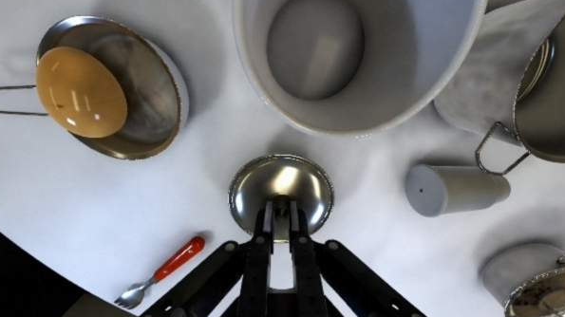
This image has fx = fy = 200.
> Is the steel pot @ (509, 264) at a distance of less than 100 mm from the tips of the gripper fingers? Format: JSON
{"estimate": false}
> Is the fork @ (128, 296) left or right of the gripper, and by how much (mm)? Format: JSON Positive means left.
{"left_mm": 201}
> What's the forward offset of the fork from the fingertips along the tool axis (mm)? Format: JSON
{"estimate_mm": 26}
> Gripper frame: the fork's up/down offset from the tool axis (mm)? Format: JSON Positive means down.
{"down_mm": 161}
